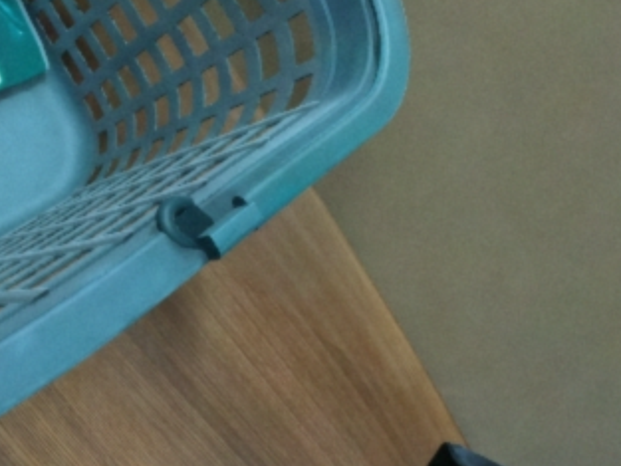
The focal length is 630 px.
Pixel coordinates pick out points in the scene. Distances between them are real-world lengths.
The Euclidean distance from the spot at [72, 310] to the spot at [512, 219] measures 45.3 cm.
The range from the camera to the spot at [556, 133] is 46.8 cm.
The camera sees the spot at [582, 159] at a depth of 46.9 cm.
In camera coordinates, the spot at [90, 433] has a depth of 42.3 cm.
